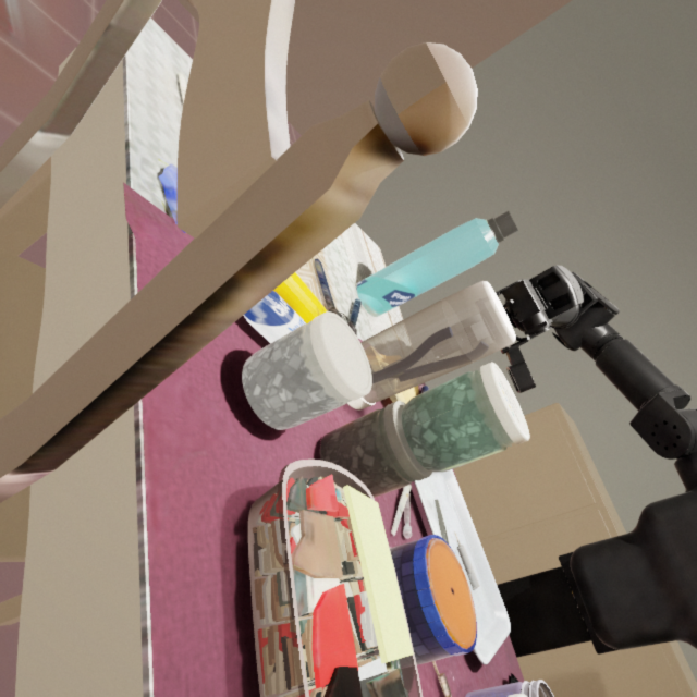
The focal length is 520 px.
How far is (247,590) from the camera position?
0.459 m

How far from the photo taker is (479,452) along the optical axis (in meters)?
0.602

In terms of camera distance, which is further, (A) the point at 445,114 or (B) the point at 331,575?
(B) the point at 331,575

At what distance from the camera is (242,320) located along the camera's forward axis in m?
0.648

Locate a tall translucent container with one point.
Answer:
(414, 363)

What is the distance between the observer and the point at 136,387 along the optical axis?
32.2cm

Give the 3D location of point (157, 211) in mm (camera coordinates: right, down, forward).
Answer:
(-216, -155, 594)

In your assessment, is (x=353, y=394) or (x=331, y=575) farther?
(x=353, y=394)

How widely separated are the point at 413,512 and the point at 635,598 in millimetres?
452

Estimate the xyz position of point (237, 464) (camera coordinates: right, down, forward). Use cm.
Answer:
(-11.0, 11.5, 52.2)

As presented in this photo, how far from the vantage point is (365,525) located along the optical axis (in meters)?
0.531

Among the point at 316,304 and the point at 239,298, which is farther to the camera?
the point at 316,304

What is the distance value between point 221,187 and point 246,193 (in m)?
0.013

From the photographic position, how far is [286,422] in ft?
1.913

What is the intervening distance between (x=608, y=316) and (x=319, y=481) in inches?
33.34

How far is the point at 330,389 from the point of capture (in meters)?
0.550

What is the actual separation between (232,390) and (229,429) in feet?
0.166

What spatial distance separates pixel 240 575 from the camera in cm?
45.9

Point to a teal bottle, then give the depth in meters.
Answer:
(422, 277), 1.025 meters
